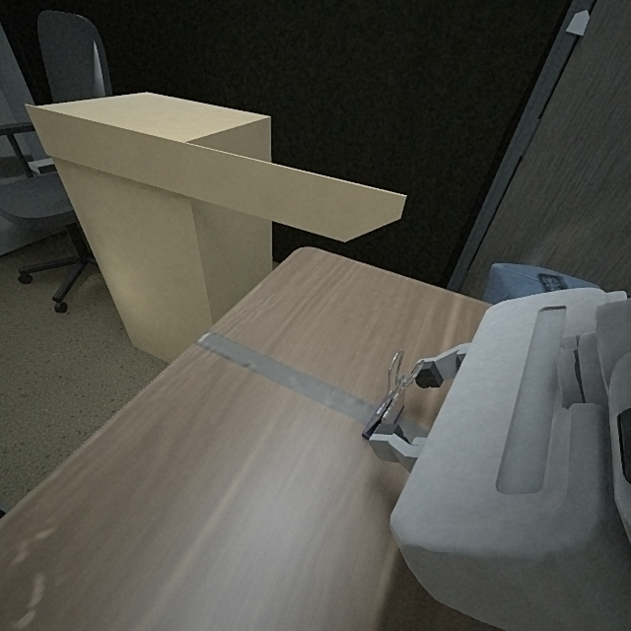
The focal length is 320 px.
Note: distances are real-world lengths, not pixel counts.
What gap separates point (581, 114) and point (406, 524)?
1535mm

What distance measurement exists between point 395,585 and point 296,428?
0.113m

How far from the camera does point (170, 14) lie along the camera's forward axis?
1443 millimetres

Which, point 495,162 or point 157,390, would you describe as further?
point 495,162

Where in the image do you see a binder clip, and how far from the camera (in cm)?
[392, 413], 24.7 cm

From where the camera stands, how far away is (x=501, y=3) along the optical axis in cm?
101.0

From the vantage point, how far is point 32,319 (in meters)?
1.549

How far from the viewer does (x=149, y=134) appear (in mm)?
735

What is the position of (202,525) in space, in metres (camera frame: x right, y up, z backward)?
(-0.070, -0.130, -0.201)

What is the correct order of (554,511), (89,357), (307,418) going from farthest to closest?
(89,357), (307,418), (554,511)

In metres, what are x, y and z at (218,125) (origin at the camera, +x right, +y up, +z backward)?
(-0.262, 0.512, -0.871)

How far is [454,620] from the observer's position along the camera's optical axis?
177 mm

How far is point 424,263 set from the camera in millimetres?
1629

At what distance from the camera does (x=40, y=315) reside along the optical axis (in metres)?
1.572

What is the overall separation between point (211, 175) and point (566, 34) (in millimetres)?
1200

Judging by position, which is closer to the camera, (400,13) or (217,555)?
(217,555)

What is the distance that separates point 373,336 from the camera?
33.7cm

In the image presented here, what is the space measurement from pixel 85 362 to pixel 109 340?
13.9 cm
